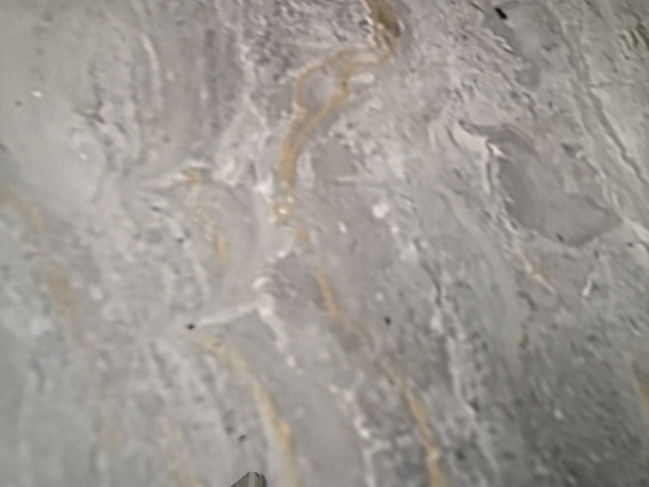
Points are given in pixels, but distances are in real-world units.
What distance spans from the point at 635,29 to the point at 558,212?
5.6 cm

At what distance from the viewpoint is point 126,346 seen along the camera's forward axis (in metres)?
0.137

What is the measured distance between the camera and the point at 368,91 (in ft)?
0.546

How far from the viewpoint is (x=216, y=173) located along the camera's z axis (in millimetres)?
154

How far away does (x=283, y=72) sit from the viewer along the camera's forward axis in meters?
0.167

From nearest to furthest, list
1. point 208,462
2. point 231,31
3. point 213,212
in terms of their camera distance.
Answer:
point 208,462, point 213,212, point 231,31

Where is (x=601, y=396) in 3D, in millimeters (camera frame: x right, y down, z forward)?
(51, 28, 140)

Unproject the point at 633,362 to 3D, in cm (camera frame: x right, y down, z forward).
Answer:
(5.8, 2.2, 14.4)

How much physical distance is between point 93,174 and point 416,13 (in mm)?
82

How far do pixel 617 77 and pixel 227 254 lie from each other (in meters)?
0.098

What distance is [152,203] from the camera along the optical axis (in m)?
0.150

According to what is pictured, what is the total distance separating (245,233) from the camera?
0.489ft

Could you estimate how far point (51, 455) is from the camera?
0.420 ft

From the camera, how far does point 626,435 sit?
0.138m

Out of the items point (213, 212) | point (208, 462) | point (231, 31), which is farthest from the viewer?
point (231, 31)

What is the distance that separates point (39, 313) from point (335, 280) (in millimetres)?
54

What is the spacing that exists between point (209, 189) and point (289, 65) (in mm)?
35

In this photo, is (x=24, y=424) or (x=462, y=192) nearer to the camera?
(x=24, y=424)

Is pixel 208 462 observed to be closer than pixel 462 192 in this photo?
Yes

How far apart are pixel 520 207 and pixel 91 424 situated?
0.092 metres

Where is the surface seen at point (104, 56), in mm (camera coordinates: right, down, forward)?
(-47, -40, 165)

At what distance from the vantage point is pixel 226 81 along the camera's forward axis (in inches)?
6.48
